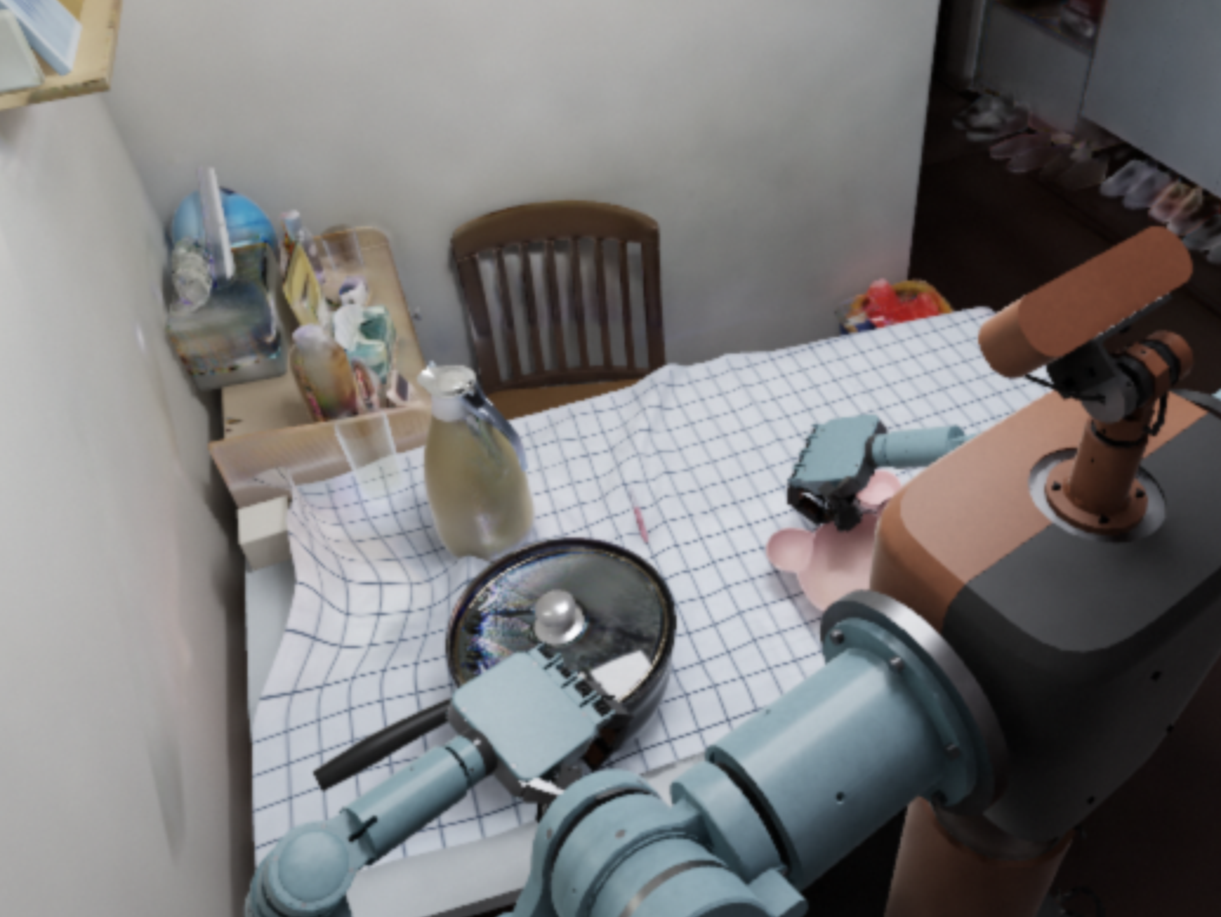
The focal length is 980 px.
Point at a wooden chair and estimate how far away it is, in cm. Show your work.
Position in the image: (604, 225)
Edges: (469, 323), (659, 280)
Size in the image = √((659 - 469)² + (323 - 280)²) = 195 px
True size ≈ 42.9 cm
Depth = focal length · true size / size in the image = 980 · 42.9 / 195 = 215.6 cm
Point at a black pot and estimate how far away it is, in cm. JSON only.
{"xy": [656, 689], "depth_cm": 110.5}
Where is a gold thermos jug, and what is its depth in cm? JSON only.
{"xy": [489, 477], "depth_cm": 128.4}
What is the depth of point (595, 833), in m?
0.587
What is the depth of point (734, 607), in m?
1.294
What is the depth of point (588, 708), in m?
0.884
